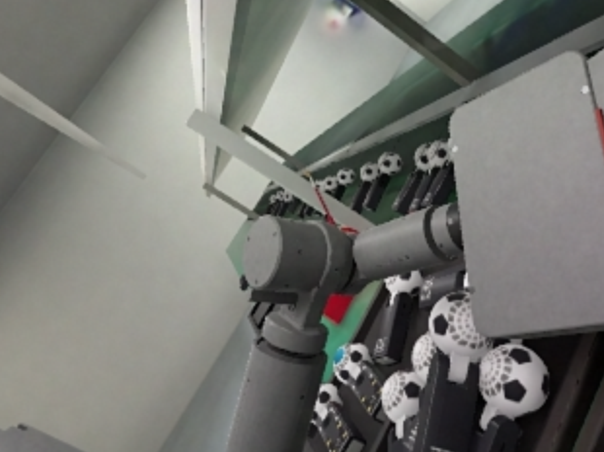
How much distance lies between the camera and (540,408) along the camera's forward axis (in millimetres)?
473

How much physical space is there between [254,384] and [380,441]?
10.65 inches

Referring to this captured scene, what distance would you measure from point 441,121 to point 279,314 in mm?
986

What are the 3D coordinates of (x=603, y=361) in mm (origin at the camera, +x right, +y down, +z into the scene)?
(266, 119, 432)

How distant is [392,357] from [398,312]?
70 millimetres

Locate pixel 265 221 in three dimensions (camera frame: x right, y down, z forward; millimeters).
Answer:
(-28, -5, 461)

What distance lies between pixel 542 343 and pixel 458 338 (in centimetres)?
11.0

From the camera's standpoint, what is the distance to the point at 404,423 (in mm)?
593

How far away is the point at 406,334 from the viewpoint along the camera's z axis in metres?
0.788

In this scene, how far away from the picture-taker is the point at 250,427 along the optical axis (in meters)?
0.479

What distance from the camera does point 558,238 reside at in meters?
0.305

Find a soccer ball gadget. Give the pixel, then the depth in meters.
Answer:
(338, 433), 0.753 meters

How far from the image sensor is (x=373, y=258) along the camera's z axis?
448 mm

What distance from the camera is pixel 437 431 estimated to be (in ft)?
1.519

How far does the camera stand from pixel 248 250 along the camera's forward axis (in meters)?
0.479
